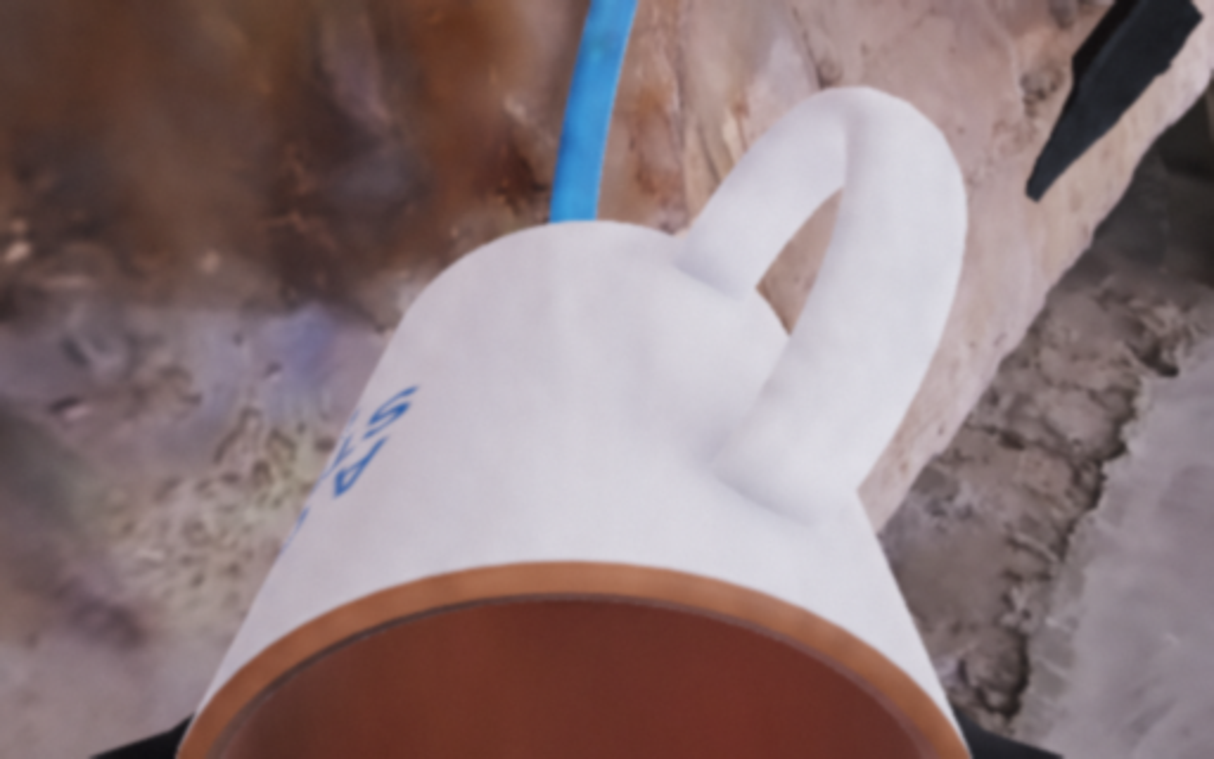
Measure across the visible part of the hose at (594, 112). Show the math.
Physical size ≈ 1.8 cm
Edges: (567, 107), (611, 116)
Size in the image = √((611 − 567)² + (116 − 107)²) = 45 px
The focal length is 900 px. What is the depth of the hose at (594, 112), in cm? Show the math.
Depth = focal length × physical size ÷ size in the image = 900 × 1.8 ÷ 45 = 36.0 cm
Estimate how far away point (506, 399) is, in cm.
10.1
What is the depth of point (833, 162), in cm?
12.1
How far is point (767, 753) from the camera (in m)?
0.139
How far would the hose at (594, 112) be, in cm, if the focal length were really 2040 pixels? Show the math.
Depth = focal length × physical size ÷ size in the image = 2040 × 1.8 ÷ 45 = 81.6 cm
